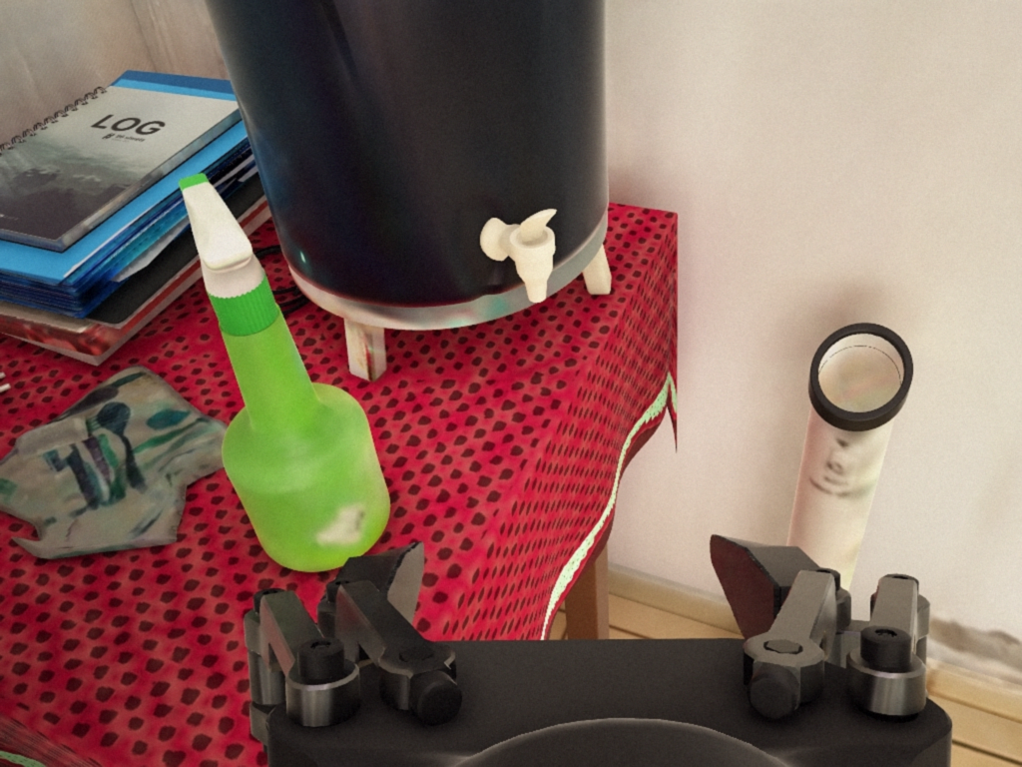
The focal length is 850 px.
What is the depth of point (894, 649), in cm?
11.2
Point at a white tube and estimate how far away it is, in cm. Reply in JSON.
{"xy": [863, 405], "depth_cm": 82.2}
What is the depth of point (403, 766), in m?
0.104
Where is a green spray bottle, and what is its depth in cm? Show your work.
Position in the image: (268, 454)
Opposite edges: (222, 463), (366, 415)
Span in the image = √((366 − 222)² + (463 − 415)²) = 152 px
Real span ≈ 8.1 cm
Distance = focal length × real span ÷ span in the image = 850 × 8.1 ÷ 152 = 45.3 cm
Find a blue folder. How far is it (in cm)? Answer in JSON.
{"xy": [42, 263], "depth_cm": 63.9}
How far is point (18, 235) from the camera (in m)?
0.652
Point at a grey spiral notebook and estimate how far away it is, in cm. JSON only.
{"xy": [84, 186], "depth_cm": 69.5}
